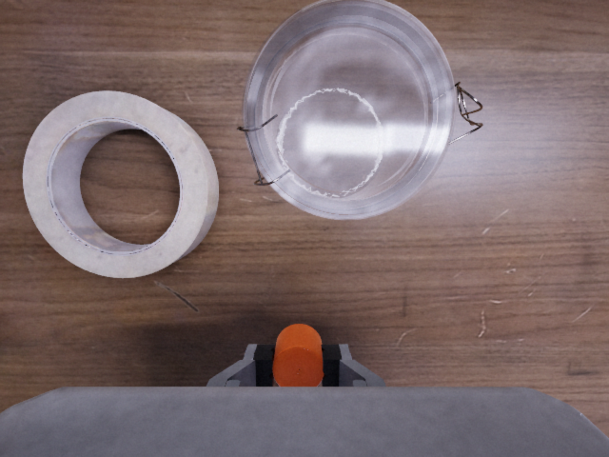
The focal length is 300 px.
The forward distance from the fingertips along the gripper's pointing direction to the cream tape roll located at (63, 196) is 4 centimetres.
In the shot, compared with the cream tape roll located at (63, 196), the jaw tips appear lower.
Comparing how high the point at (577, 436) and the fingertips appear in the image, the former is lower.
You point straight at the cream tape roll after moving 15 centimetres to the left and 9 centimetres up.
